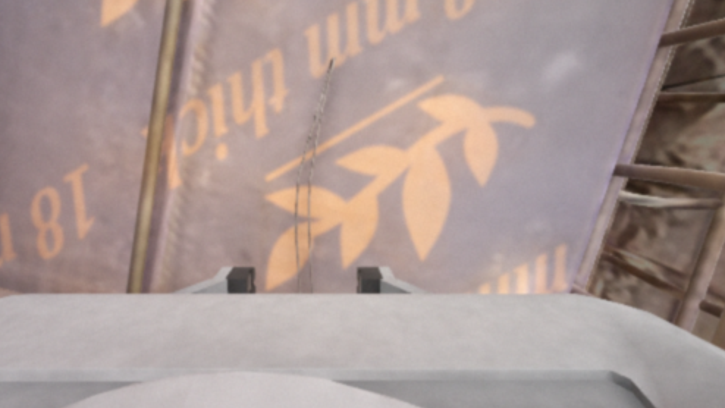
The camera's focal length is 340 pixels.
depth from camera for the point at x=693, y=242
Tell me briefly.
Around 33.0 centimetres.

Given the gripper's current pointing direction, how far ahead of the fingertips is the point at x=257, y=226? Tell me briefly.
4.1 centimetres forward.

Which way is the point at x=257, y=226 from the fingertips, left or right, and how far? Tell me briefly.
About 3.1 centimetres left.

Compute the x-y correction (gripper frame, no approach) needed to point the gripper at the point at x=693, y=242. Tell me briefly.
It's 36.6 centimetres right and 3.3 centimetres down.

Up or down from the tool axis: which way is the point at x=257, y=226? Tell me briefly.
Go up.

